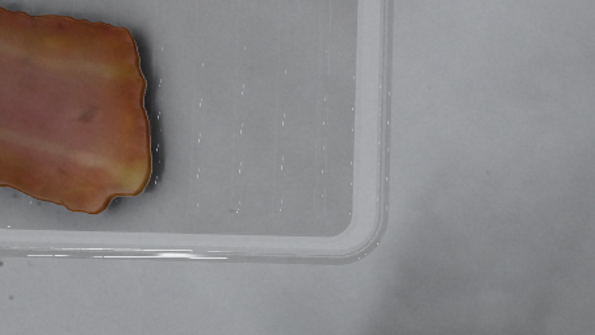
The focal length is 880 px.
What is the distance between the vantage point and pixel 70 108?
0.24 m

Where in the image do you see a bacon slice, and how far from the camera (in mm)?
(7, 92), 238 mm

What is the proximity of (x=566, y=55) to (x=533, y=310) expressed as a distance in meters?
0.07

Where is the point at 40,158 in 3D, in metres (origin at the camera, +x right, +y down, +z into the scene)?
(-0.067, -0.002, 0.235)

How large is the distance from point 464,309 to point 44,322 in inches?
4.37

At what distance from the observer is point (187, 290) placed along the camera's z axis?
0.771 feet

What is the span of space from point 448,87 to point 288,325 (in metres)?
0.08

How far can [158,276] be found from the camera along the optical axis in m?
0.24

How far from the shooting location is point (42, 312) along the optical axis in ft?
0.78

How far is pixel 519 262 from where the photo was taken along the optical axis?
229mm

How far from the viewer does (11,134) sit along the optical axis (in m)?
0.24

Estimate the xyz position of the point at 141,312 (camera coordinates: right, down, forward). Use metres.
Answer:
(-0.041, 0.038, 0.235)

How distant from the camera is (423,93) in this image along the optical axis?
0.775ft

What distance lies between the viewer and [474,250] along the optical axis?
0.23 metres
